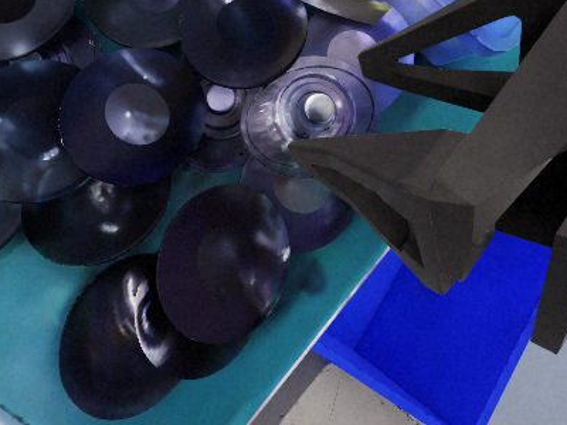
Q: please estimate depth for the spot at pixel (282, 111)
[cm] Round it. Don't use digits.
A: eighteen centimetres
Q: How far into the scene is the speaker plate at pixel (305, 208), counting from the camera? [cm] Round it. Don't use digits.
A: nineteen centimetres
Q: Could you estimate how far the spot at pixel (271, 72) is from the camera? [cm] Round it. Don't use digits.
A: seventeen centimetres
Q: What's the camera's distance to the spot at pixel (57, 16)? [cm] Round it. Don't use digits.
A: thirteen centimetres
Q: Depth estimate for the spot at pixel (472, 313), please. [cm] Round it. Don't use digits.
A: eighty-one centimetres
